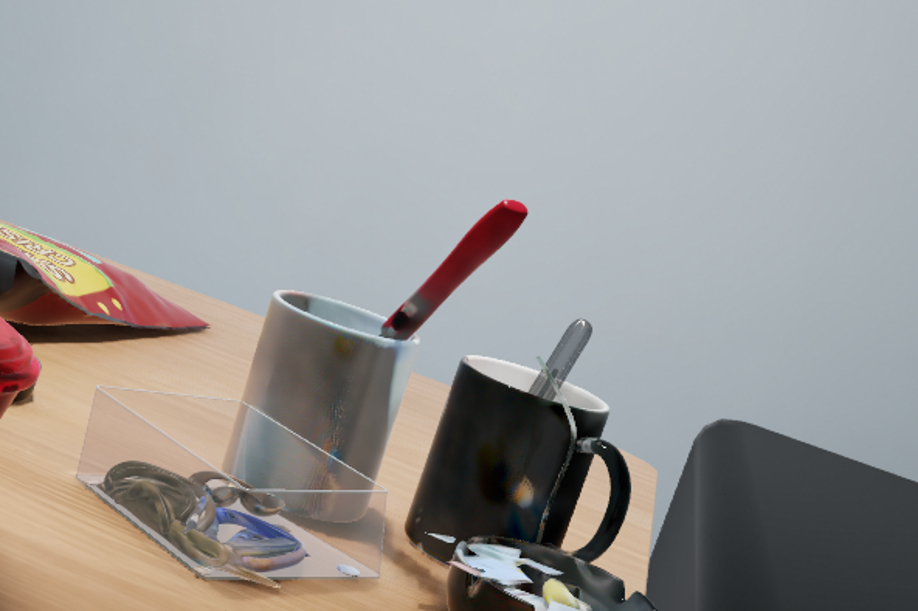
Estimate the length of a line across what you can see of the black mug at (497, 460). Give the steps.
True size ≈ 9.9 cm
Edges: (426, 460), (624, 460)
Apparent size = 624 - 426 = 198 px
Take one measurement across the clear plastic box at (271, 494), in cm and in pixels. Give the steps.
True size ≈ 14.0 cm
Edges: (76, 474), (385, 506)
Apparent size = √((385 - 76)² + (506 - 474)²) = 311 px
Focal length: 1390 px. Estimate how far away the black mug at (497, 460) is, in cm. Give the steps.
Depth = focal length · true size / apparent size = 1390 · 9.9 / 198 = 69.5 cm
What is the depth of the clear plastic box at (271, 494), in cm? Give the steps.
Depth = focal length · true size / apparent size = 1390 · 14.0 / 311 = 62.6 cm
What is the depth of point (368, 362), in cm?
66.2
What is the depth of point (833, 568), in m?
1.107
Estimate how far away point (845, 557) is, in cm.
116.0
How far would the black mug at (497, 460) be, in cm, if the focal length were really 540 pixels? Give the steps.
Depth = focal length · true size / apparent size = 540 · 9.9 / 198 = 27.0 cm
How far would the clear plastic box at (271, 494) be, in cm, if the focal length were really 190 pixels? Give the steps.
Depth = focal length · true size / apparent size = 190 · 14.0 / 311 = 8.6 cm
